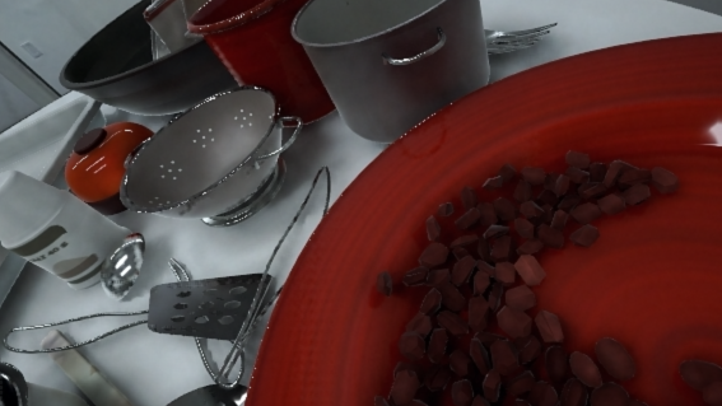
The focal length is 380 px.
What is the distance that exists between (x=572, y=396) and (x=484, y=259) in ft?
0.162

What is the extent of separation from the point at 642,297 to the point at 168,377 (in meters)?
0.182

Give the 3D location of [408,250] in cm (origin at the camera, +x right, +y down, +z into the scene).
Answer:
(1.9, 1.8, 14.8)

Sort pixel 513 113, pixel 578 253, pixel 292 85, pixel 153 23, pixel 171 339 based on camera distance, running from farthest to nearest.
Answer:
pixel 153 23 > pixel 292 85 > pixel 171 339 > pixel 513 113 > pixel 578 253

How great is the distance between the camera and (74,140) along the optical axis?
1.073 feet

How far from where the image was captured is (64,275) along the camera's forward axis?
22.1 cm

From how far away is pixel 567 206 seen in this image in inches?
5.43

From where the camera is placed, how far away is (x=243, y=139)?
246mm

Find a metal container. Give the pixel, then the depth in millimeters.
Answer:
(397, 19), 231 millimeters

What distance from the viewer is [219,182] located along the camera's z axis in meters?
0.173

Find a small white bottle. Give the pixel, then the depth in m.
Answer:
[65,227], 0.208 m

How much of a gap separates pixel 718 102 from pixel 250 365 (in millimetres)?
204

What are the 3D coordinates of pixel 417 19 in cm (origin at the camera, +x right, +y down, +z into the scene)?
(2.3, -7.4, 14.6)

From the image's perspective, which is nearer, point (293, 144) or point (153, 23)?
point (293, 144)

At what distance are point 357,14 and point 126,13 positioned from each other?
1.245ft

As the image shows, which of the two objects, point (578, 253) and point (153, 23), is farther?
point (153, 23)

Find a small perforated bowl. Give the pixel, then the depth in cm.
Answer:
(205, 163), 24.5 cm

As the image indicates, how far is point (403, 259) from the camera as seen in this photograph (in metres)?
0.146

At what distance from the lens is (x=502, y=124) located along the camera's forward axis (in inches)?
6.34

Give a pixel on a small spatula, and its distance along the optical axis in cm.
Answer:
(161, 306), 18.5 cm

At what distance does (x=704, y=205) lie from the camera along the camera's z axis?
124 millimetres
